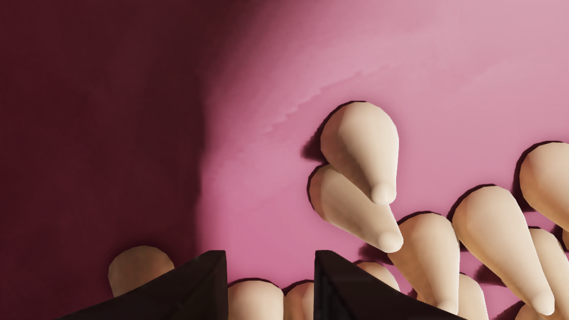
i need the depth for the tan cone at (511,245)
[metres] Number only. 0.155
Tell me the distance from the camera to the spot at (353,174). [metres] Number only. 0.145
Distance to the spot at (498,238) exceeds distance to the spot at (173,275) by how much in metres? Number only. 0.078
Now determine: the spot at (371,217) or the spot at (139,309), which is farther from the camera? spot at (371,217)
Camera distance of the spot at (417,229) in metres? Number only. 0.169
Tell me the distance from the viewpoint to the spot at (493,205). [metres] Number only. 0.164
